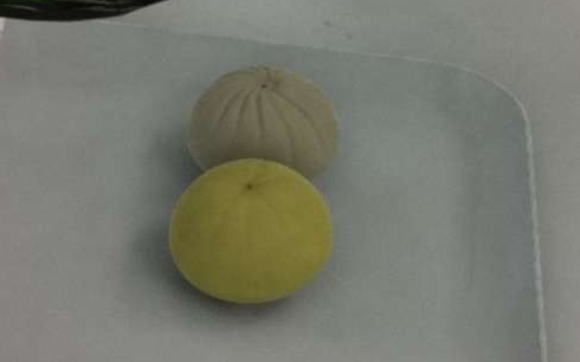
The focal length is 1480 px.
Who is nearer to the camera, pixel (85, 148) or the yellow steamed bun near (245, 227)?
yellow steamed bun near (245, 227)
Give me the range from the camera to pixel (250, 213). Give it in centimeters. Digits only.
47.1
What's the 3D distance pixel (133, 259) to the yellow steamed bun near (245, 227), in centimeters? Digits only.
5.2
Under 76 centimetres from the camera, pixel (166, 55)? Answer yes or no.
yes
What's the z-distance of pixel (301, 262) from the camera, in centimeters? Digits only.
47.4
dist pixel (250, 213) to pixel (301, 262), in centimeters? Digits only.
2.3
Please report the distance between the lens and pixel (121, 241). Give it in centimeters. Digits only.
50.9
